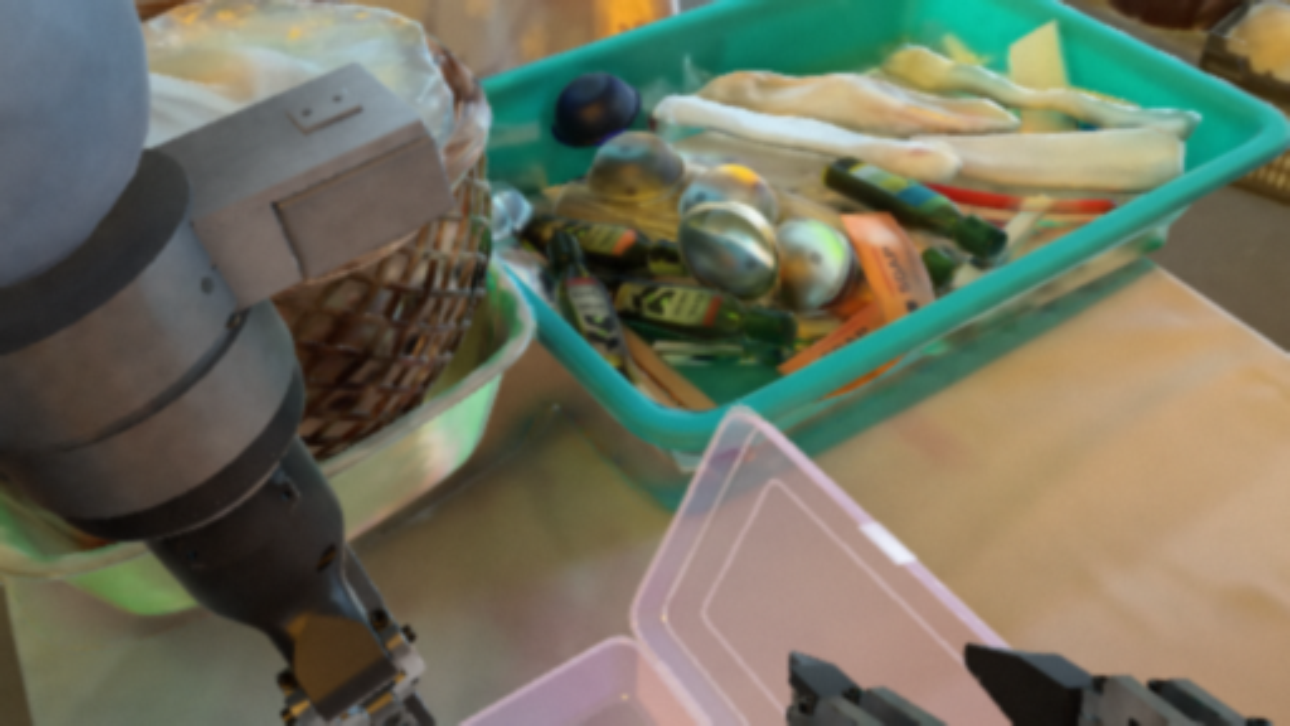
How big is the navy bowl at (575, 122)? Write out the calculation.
True size ≈ 5.1 cm
Edges: (554, 110), (639, 110)
Size in pixels = 639 - 554 = 85 px
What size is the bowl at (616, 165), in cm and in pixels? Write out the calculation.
True size ≈ 5.7 cm
Edges: (589, 167), (684, 167)
Size in pixels = 684 - 589 = 95 px
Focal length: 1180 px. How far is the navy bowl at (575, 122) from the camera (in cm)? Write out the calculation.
Depth = focal length * true size / size in pixels = 1180 * 5.1 / 85 = 70.8 cm
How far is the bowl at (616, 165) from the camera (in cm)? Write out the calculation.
Depth = focal length * true size / size in pixels = 1180 * 5.7 / 95 = 70.8 cm
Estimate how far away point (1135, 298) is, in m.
0.664
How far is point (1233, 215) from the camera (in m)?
1.918
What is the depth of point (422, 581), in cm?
53.1
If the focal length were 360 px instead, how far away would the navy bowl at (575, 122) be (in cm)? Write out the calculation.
Depth = focal length * true size / size in pixels = 360 * 5.1 / 85 = 21.6 cm
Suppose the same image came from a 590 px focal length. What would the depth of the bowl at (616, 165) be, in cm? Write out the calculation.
Depth = focal length * true size / size in pixels = 590 * 5.7 / 95 = 35.4 cm
